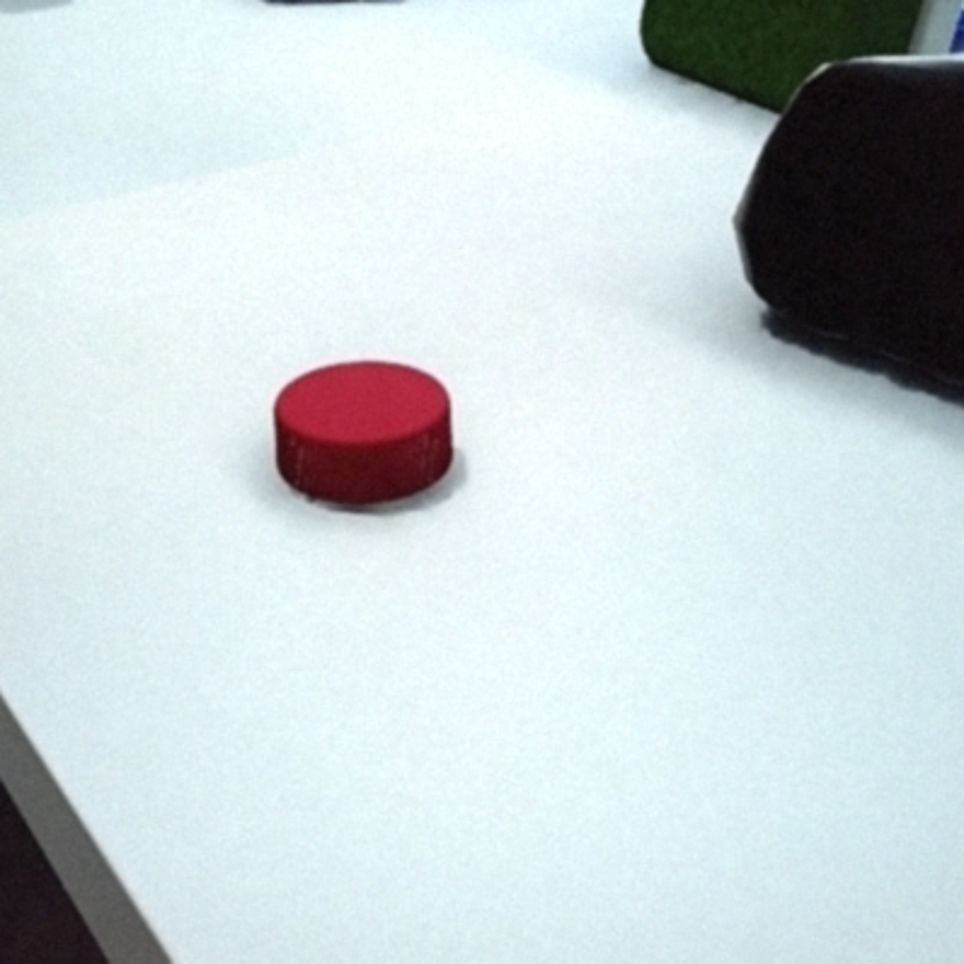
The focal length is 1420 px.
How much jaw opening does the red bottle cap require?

Approximately 0.031 meters.

